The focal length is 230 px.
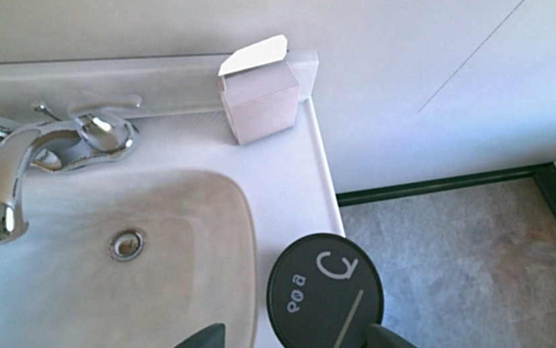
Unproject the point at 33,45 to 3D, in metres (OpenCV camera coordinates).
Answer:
(-0.245, -0.131, 0.252)

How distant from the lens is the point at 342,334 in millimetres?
139

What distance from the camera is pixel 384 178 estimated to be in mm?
902

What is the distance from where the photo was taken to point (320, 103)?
0.398 m

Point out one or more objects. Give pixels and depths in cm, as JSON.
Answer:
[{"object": "cardboard box", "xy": [257, 117], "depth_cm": 27.3}, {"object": "faucet", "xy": [43, 145], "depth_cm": 25.4}]

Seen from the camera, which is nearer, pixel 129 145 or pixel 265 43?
pixel 265 43

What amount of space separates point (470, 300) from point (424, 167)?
666 millimetres

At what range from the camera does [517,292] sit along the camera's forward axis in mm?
987

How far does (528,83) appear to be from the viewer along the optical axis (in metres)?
0.422

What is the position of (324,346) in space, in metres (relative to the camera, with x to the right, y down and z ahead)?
(0.029, 0.102, 0.137)

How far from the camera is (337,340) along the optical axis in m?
0.138

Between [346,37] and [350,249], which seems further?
[346,37]

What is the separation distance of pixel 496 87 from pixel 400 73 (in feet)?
0.827

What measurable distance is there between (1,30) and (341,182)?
2.696ft

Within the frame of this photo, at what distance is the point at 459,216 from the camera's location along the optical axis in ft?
3.621

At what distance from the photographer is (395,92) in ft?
1.300

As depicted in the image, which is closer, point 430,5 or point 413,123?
point 430,5

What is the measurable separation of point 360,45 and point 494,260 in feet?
4.374
